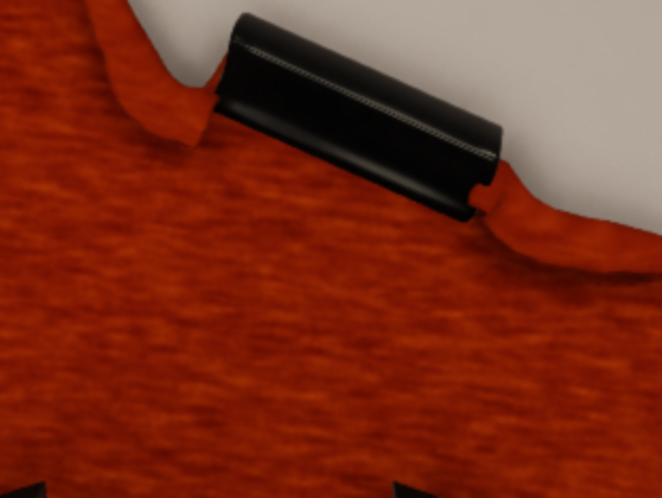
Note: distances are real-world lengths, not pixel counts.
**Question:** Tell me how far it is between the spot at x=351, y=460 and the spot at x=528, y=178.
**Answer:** 5.7cm.

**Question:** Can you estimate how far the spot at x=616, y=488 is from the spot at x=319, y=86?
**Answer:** 8.4cm.

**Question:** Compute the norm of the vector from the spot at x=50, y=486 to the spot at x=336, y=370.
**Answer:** 5.3cm.

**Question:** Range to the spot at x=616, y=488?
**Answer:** 20.2cm.

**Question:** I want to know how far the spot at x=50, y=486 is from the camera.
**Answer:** 19.9cm.

